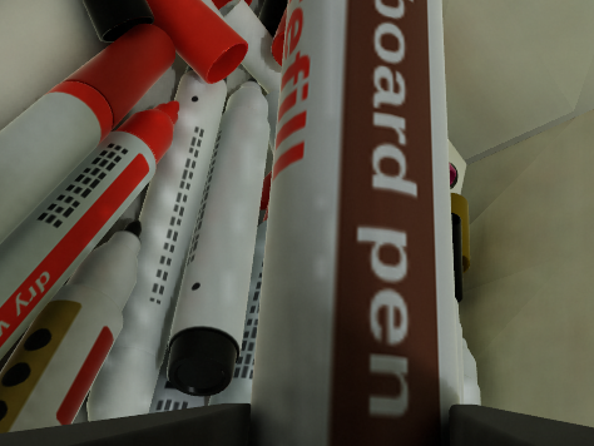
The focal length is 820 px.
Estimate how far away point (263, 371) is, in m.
0.07
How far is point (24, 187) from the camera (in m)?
0.18
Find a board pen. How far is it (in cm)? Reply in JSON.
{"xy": [372, 332], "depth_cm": 6.4}
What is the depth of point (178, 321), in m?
0.19
